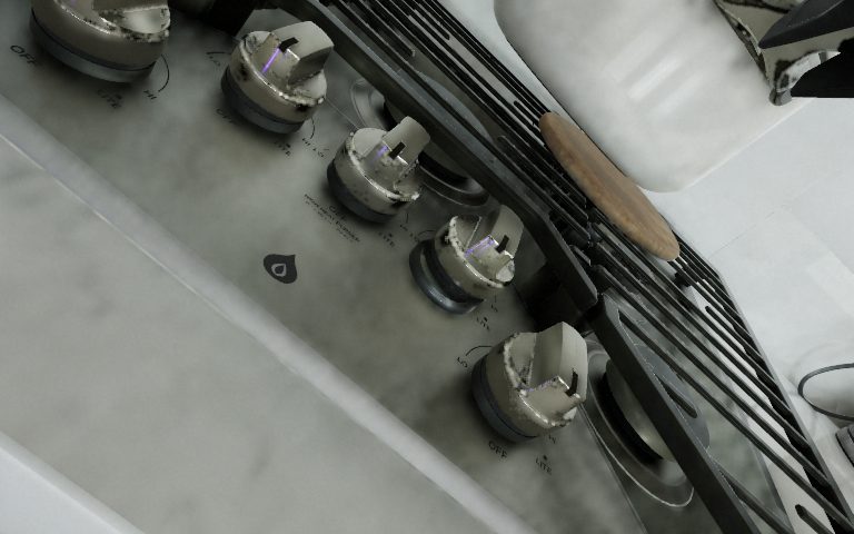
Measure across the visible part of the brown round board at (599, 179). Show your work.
True size ~ 17.2 cm
Opposite edges: (539, 119), (677, 256)
Size in the image = sqrt((677 - 539)**2 + (256 - 119)**2) = 194 px
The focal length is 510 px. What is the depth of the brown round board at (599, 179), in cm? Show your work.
Distance = focal length * true size / size in the image = 510 * 17.2 / 194 = 45.2 cm
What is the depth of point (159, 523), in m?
0.12
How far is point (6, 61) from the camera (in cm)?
16.6
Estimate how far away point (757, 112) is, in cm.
28.5
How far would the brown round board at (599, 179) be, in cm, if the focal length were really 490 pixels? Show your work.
Distance = focal length * true size / size in the image = 490 * 17.2 / 194 = 43.4 cm
